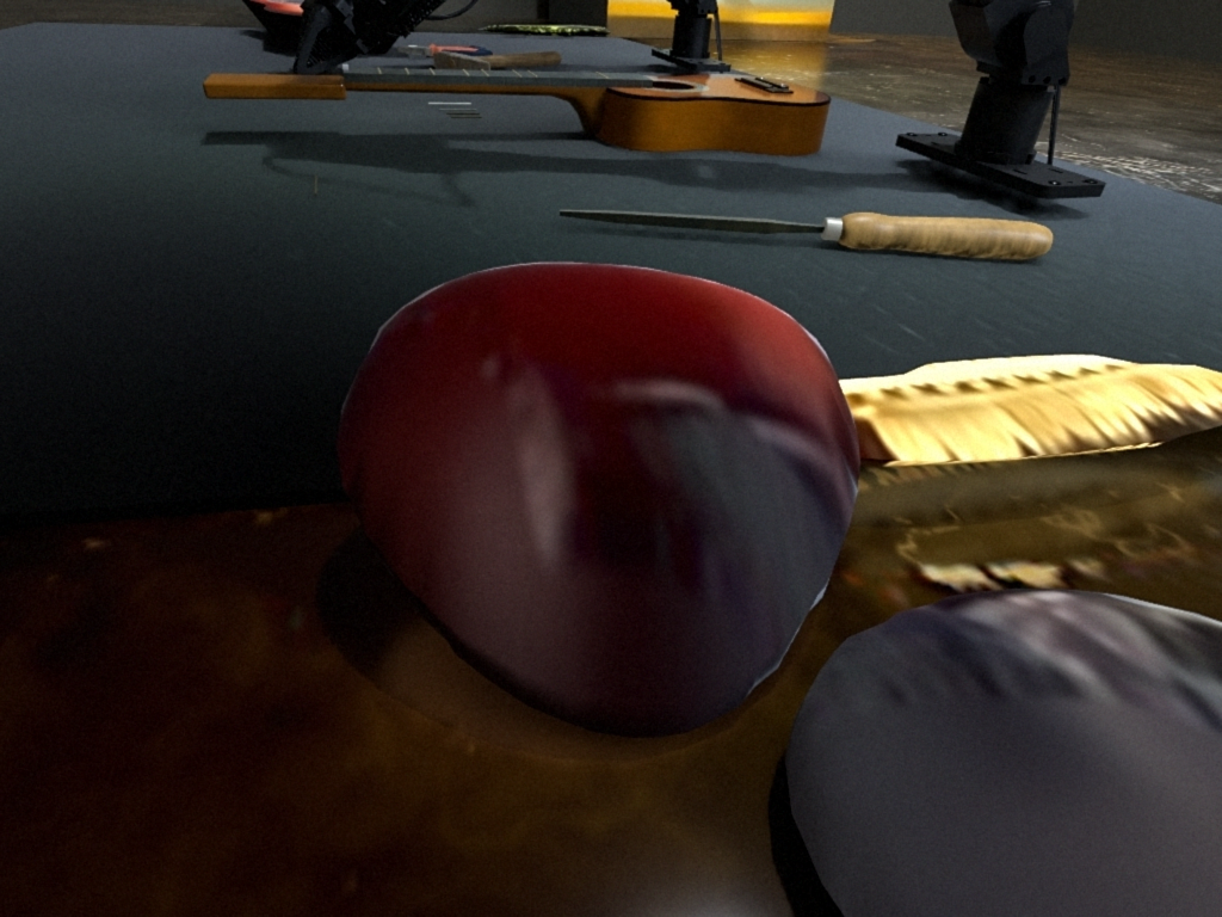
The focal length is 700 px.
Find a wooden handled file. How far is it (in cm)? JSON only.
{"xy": [946, 238], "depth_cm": 47.6}
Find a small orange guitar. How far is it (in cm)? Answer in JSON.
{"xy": [662, 100], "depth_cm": 67.3}
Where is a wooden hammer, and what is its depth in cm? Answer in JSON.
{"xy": [463, 63], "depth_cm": 104.5}
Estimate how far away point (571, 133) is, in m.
0.755
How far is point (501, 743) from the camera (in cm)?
17.6
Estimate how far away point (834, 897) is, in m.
0.138
